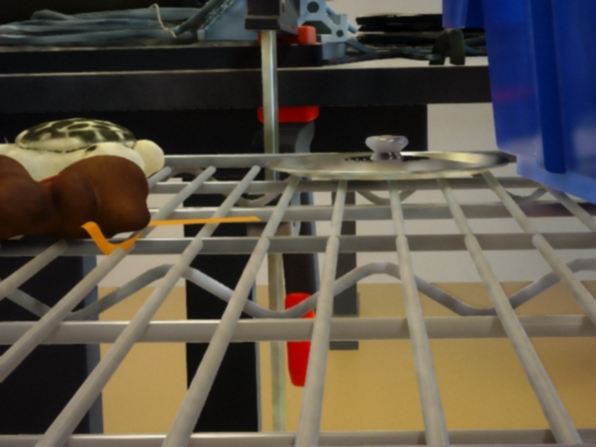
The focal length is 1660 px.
From the camera, how far is the point at (109,270)? I need it in mm. Tell me briefly. The point at (109,270) sits about 439 millimeters away.
What depth would a depth sensor at the camera report for the brown animal toy at (81,191)? I need it in mm. Tell me briefly. About 474 millimeters from the camera.
How far is the brown animal toy at (81,191) to the silver lid at (359,163)? I need it in mm. Tell me briefly. About 204 millimeters.
Need depth of the silver lid at (359,163) from the camera. I need it in mm. Tell me briefly. Estimated at 658 millimeters.
